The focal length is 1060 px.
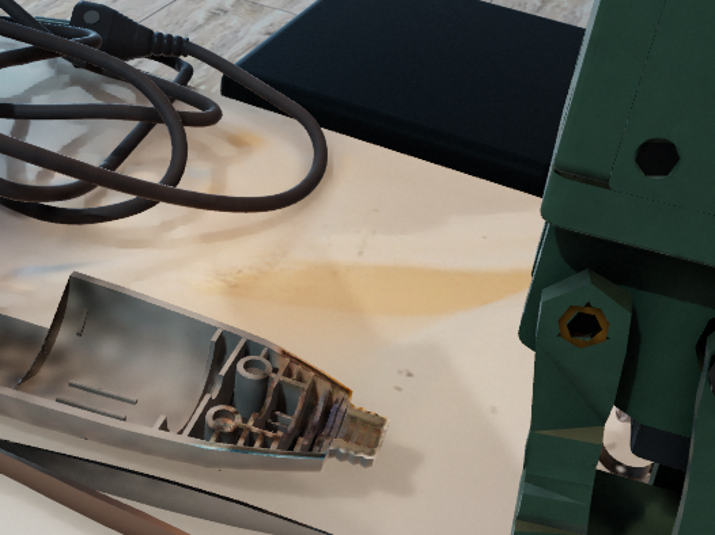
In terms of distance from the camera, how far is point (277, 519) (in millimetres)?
250

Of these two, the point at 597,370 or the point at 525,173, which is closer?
the point at 597,370

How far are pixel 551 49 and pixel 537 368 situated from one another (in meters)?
1.177

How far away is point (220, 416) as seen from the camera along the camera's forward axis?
10.06 inches

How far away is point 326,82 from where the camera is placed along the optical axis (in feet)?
3.671

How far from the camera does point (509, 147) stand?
3.464 ft

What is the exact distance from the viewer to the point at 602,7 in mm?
108

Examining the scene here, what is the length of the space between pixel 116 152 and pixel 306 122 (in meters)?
0.074

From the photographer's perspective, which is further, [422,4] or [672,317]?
[422,4]

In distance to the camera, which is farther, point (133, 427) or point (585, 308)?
point (133, 427)

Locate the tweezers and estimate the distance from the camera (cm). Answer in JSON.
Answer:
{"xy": [64, 474], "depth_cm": 25.9}

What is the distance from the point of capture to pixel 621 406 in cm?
13.7

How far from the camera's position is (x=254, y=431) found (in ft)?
0.821

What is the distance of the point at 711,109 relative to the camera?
0.109 metres

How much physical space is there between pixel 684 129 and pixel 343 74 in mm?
1047

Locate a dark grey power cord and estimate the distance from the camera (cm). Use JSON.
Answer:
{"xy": [95, 40], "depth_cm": 38.4}

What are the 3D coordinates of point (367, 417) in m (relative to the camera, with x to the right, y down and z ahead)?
(0.002, 0.037, 0.261)

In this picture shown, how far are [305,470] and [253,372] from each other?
0.108 ft

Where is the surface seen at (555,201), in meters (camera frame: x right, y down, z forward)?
(0.022, -0.007, 0.118)
